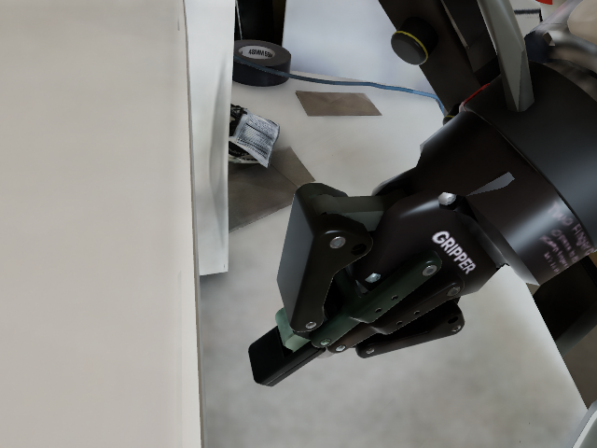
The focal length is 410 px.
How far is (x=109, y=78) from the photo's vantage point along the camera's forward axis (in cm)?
16.9

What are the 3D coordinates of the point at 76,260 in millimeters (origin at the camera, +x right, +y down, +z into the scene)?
(-53, 9, 98)

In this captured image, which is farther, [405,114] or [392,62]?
[392,62]

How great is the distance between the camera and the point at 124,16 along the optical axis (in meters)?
0.225

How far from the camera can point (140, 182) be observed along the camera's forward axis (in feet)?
0.403

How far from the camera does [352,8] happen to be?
1.426m

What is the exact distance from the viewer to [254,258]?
0.525 m

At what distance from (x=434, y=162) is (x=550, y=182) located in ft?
0.124

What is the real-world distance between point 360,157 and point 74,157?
2.108 feet

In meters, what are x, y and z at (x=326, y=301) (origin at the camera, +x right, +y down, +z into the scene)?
(0.014, 0.038, 0.203)

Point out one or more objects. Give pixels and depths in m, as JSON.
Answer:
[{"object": "power cable", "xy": [282, 74], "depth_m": 0.862}, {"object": "brown paper rectangle", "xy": [315, 101], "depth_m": 0.875}]

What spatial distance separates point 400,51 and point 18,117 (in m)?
0.160

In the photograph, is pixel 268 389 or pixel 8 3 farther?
pixel 268 389

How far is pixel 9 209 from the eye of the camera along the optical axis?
108mm

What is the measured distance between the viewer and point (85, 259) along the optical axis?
9.9cm

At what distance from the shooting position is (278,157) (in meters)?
0.698

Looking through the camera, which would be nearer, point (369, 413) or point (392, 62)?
point (369, 413)

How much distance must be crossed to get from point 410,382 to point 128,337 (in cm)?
39.5
